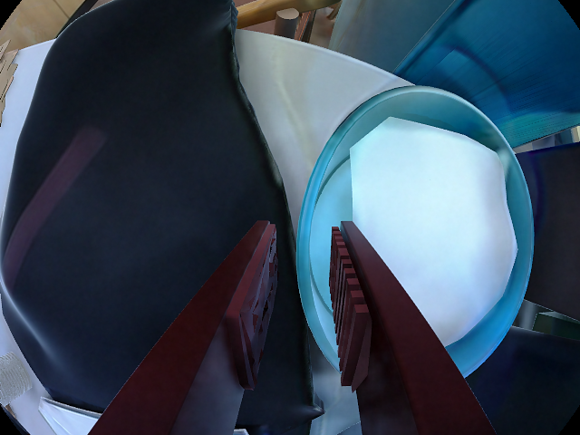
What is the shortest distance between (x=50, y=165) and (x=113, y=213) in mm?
58

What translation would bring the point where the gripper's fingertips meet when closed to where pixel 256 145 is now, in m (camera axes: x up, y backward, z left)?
(0.046, -0.033, 0.020)

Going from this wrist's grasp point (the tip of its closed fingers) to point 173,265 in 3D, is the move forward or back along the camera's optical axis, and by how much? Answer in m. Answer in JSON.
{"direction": "forward", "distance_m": 0.031}

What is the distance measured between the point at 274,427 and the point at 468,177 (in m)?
0.19

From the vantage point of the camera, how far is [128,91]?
0.10 m

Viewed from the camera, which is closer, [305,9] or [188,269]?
[188,269]

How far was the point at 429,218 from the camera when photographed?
85 mm

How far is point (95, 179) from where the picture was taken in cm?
9.6

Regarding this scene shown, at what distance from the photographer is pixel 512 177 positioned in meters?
0.10

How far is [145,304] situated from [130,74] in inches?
5.02

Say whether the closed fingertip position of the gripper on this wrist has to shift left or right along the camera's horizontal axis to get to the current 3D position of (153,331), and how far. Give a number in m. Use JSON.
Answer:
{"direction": "left", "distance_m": 0.079}

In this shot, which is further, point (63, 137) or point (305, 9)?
point (305, 9)

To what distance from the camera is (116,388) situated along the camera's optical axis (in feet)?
0.34

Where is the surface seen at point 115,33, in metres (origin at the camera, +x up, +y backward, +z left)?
(0.110, -0.084, 0.104)

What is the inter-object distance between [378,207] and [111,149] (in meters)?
0.13

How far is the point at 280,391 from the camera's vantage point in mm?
108

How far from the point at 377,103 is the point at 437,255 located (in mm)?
67

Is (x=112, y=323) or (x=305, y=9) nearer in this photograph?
(x=112, y=323)

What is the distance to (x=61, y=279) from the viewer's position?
0.09 metres

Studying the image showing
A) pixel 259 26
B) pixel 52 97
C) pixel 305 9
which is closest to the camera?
pixel 52 97

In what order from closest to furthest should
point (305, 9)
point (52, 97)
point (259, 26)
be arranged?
point (52, 97), point (305, 9), point (259, 26)

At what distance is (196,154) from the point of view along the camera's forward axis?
10.7 centimetres

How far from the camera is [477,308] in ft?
0.31

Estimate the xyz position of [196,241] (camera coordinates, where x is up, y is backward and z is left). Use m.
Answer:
(-0.012, -0.108, 0.045)

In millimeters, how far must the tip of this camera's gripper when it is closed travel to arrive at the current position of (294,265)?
42

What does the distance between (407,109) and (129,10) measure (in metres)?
0.18

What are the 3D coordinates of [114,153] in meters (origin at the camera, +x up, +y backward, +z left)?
(0.034, -0.100, 0.094)
